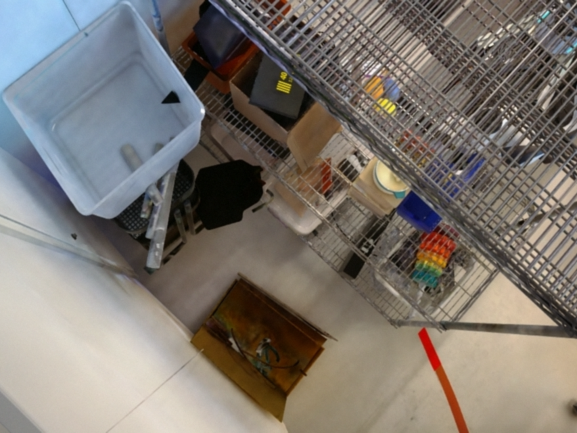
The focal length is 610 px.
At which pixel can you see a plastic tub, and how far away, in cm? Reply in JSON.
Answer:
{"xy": [84, 130], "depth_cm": 190.8}

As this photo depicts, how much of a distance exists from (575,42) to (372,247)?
1064 mm

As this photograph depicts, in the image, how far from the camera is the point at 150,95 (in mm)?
1978

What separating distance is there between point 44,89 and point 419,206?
1253 millimetres

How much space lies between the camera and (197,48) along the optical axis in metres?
1.954

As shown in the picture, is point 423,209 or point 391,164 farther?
point 423,209

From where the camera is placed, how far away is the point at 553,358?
2774 millimetres

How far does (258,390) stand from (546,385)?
1.381m

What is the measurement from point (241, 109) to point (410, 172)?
3.169 feet

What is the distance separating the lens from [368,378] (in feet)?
8.828

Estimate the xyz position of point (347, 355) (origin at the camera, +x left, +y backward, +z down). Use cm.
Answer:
(-26.2, -269.9, 61.9)

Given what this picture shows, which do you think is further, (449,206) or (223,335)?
(223,335)

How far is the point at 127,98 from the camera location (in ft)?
6.429

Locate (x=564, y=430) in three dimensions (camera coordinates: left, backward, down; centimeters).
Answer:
(-124.2, -272.6, 96.3)

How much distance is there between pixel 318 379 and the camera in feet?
8.769

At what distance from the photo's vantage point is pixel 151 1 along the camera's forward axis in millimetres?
1674

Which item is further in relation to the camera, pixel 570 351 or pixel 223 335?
pixel 570 351

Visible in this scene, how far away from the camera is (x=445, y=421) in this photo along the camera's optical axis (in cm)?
268.9
